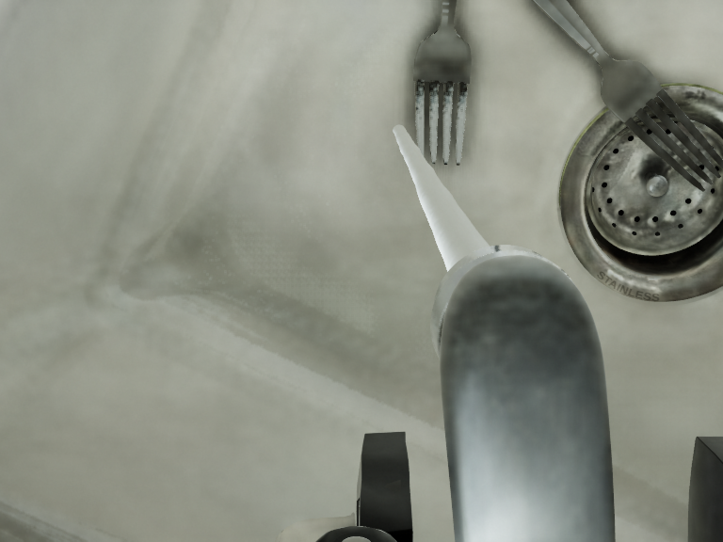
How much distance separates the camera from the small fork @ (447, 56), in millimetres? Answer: About 462 mm.
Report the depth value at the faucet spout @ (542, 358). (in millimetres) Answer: About 139 mm.
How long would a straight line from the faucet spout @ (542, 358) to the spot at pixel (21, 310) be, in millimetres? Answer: About 305 mm.
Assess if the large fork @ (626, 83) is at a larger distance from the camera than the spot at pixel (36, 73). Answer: Yes.
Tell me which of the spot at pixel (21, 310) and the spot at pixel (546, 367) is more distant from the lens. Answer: The spot at pixel (21, 310).
